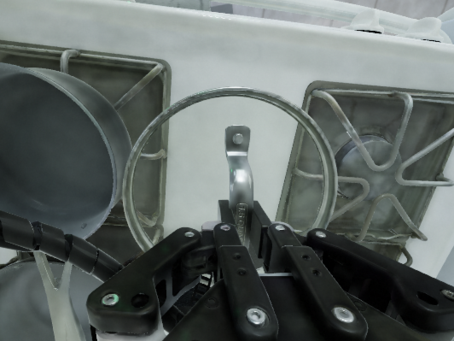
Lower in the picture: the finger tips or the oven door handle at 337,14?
the finger tips
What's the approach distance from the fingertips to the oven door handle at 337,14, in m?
0.297 m
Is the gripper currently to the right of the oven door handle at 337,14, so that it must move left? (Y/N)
N
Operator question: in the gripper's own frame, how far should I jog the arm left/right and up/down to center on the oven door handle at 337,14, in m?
0.204 m right / 0.202 m up
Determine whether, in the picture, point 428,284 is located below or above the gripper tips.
below
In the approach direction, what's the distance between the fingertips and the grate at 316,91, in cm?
16.1 cm
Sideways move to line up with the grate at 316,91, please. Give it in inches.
4.8 in right
